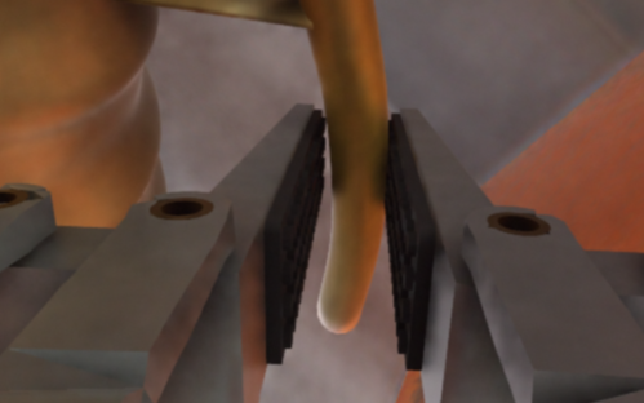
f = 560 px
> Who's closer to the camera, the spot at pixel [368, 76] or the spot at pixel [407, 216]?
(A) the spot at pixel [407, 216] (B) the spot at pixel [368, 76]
(A) the spot at pixel [407, 216]
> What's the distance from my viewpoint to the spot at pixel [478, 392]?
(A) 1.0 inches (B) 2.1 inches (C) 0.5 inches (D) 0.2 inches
(B) 2.1 inches
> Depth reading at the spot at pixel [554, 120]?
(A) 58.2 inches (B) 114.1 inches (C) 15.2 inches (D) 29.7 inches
(C) 15.2 inches
